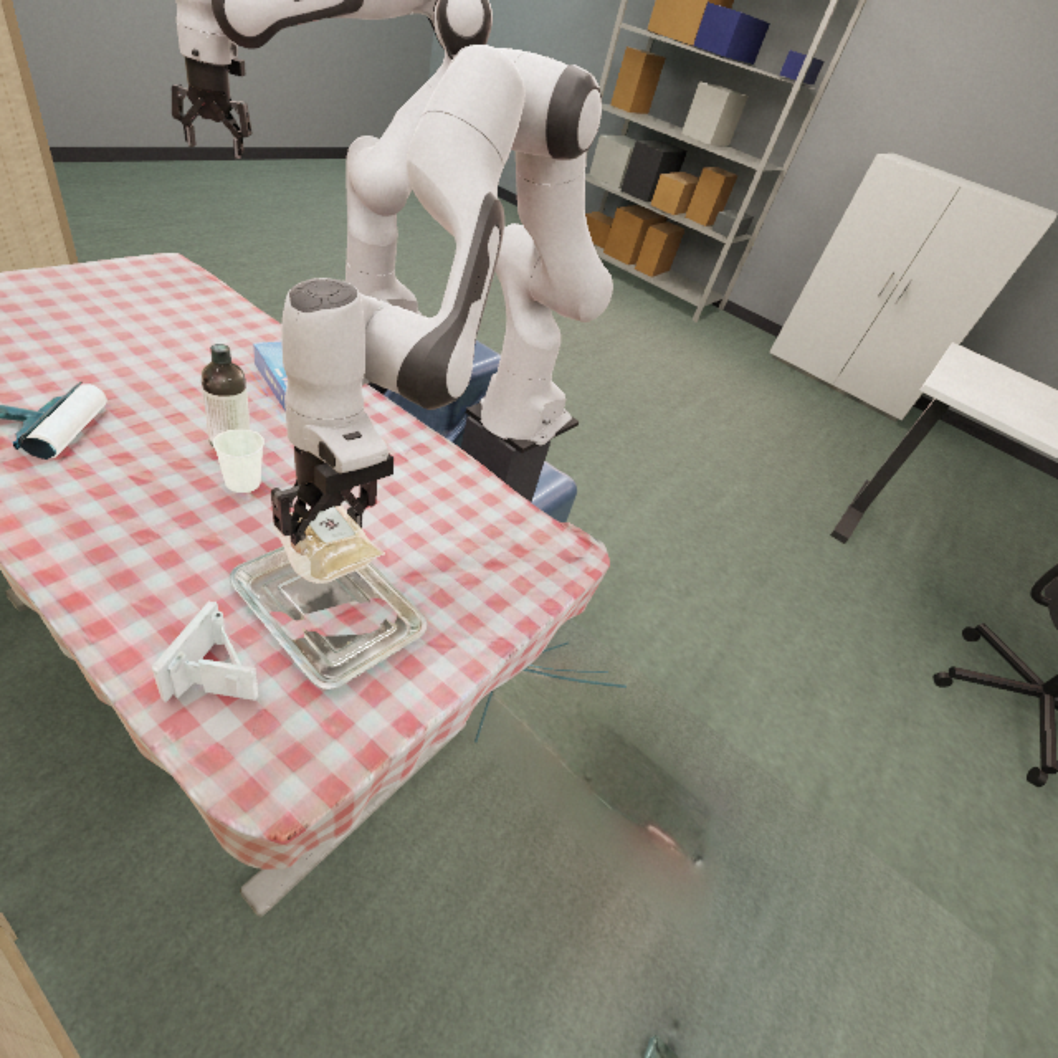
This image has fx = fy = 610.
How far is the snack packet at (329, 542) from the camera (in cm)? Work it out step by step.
Actual span ≈ 9.9 cm
Opposite edges: (289, 559), (361, 530)
Apparent span = sqrt((361 - 289)^2 + (559 - 530)^2) = 78 px
Distance = focal length * actual span / apparent span = 610 * 9.9 / 78 = 77.4 cm
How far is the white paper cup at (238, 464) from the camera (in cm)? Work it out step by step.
Actual span ≈ 10.2 cm
Opposite edges: (238, 429), (238, 492)
Apparent span = 492 - 429 = 63 px
Distance = focal length * actual span / apparent span = 610 * 10.2 / 63 = 98.8 cm
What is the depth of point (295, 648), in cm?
80.9
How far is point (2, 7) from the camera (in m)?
1.36
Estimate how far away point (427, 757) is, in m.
1.49
